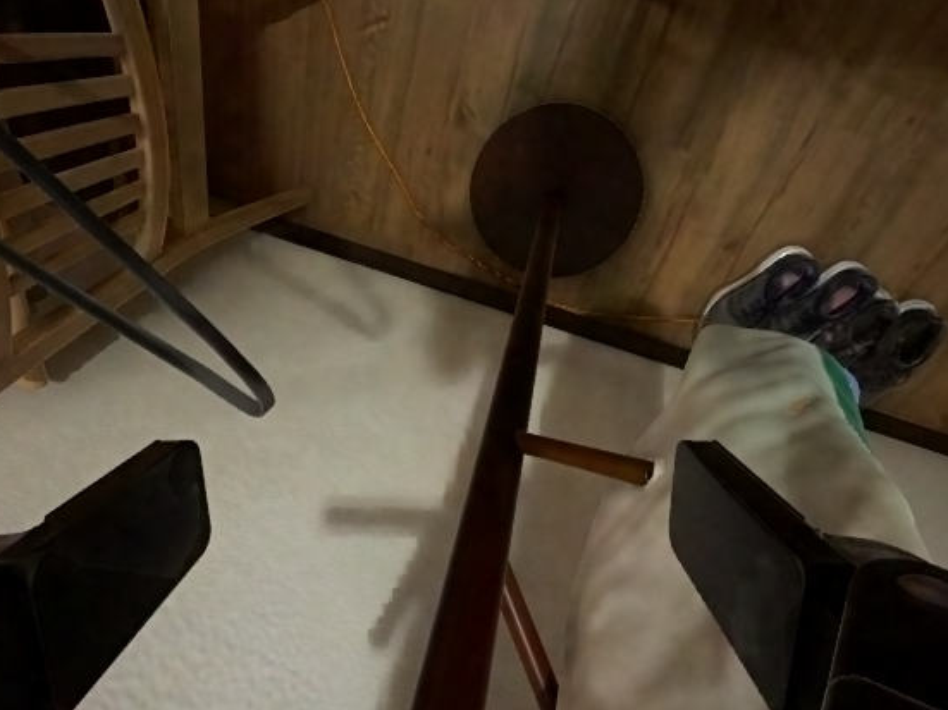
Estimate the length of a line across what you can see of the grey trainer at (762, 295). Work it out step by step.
Physical size ≈ 10.9 cm
Endpoints: (748, 275), (776, 314)
Size in the image = √((776 - 748)² + (314 - 275)²) = 48 px
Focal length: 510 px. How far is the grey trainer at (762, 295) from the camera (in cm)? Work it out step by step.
Distance from the camera = focal length · physical size / size in the image = 510 · 10.9 / 48 = 115.8 cm
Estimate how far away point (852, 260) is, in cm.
113.3
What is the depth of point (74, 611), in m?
0.06
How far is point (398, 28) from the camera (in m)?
1.07
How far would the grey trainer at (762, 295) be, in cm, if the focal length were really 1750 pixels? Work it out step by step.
Distance from the camera = focal length · physical size / size in the image = 1750 · 10.9 / 48 = 397.4 cm
